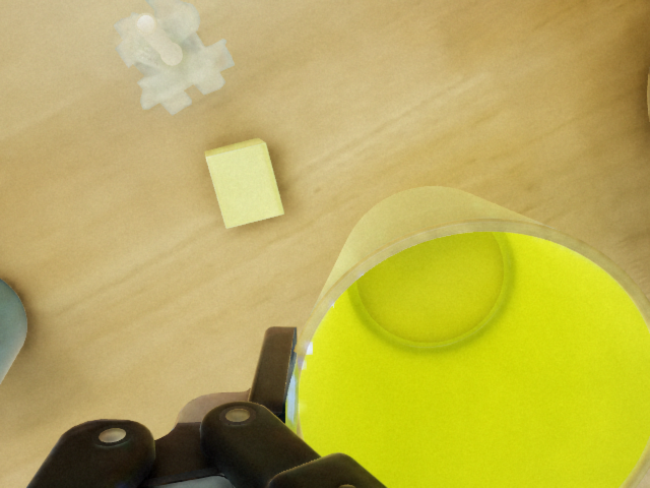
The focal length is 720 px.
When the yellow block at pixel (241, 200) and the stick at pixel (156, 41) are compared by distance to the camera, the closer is the stick.
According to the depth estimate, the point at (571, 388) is 17.7 centimeters from the camera.
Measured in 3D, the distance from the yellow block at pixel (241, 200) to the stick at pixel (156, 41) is 9.0 centimeters.
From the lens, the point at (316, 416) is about 16.0 centimeters away.
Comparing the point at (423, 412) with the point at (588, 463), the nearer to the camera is the point at (588, 463).
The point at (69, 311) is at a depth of 36.7 centimeters.
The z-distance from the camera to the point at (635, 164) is 34.8 centimeters.
